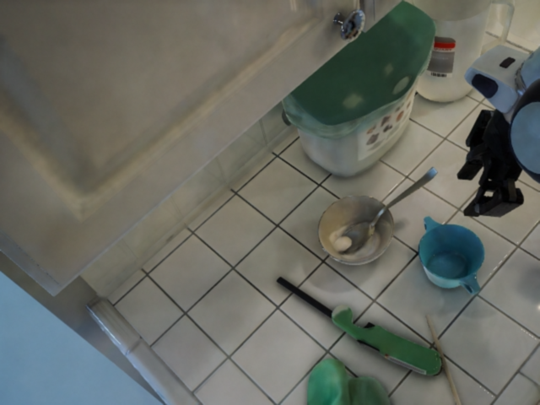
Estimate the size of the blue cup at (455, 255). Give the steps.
True span ≈ 9.6 cm
Opposite edges: (418, 247), (482, 262)
Apparent span = √((482 - 418)² + (262 - 247)²) = 66 px
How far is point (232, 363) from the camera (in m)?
0.923
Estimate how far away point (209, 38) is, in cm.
44.6
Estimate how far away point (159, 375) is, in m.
0.928
